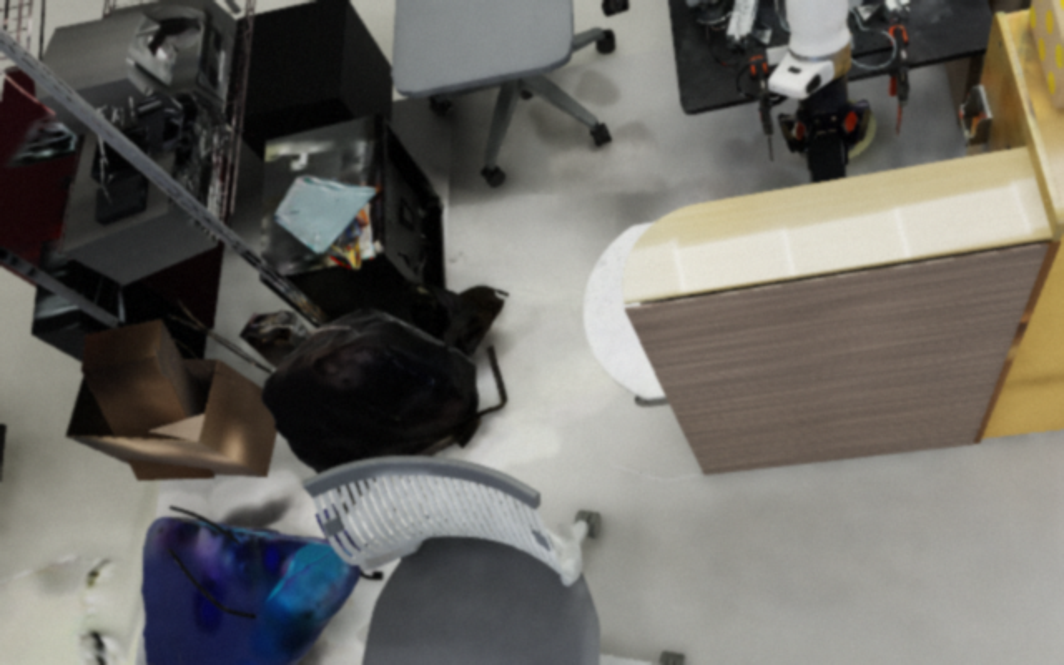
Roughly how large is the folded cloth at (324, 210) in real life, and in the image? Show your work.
True span: about 22.7 cm
Endpoints: (286, 193), (372, 233)
Span in pixels = sqrt((372 - 286)^2 + (233 - 193)^2) = 95 px
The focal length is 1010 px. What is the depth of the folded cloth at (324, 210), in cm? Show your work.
Distance = focal length * true span / span in pixels = 1010 * 22.7 / 95 = 241.3 cm
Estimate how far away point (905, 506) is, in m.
2.283
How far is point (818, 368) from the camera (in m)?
1.831
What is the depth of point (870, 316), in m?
1.635
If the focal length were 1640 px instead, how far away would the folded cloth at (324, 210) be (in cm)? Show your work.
Distance = focal length * true span / span in pixels = 1640 * 22.7 / 95 = 391.9 cm
